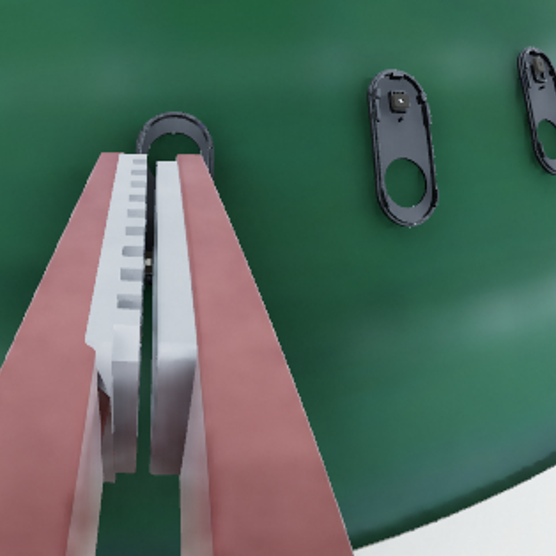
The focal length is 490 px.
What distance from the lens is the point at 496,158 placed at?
4.14 inches

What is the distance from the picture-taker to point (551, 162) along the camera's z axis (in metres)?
0.108

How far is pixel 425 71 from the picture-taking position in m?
0.101

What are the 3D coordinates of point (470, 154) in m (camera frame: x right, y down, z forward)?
(0.044, -0.025, 0.103)

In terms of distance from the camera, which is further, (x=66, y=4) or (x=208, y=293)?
(x=66, y=4)

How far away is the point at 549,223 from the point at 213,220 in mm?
94

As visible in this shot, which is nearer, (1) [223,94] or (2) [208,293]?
(2) [208,293]

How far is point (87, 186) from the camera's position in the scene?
5.6cm

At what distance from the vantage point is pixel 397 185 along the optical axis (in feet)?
0.321

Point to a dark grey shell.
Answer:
[162, 126]

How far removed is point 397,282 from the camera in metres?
0.097

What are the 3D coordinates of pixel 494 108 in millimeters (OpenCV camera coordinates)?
(54, -36, 106)

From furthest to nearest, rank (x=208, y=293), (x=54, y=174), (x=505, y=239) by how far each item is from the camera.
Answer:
(x=505, y=239) > (x=54, y=174) > (x=208, y=293)

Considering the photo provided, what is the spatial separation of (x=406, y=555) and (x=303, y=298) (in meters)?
0.061

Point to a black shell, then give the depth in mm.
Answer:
(401,128), 97 mm

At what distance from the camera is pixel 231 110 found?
0.292 feet

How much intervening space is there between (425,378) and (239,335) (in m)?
0.072

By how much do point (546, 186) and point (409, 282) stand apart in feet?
0.154

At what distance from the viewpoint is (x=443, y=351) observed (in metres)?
0.100
